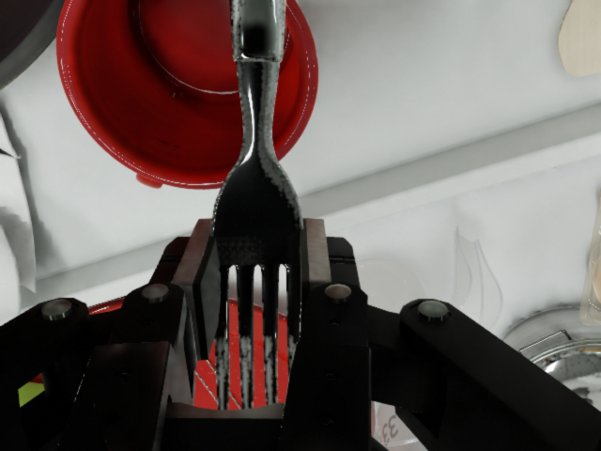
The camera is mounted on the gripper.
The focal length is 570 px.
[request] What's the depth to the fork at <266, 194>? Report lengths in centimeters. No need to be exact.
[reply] 14 centimeters
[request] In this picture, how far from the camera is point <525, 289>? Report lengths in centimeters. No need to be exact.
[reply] 37 centimeters
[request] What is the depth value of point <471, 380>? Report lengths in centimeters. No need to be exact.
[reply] 9 centimeters
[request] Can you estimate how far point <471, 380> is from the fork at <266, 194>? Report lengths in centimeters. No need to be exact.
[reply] 7 centimeters
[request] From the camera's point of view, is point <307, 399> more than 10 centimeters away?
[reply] no
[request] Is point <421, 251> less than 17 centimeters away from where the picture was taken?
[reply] no
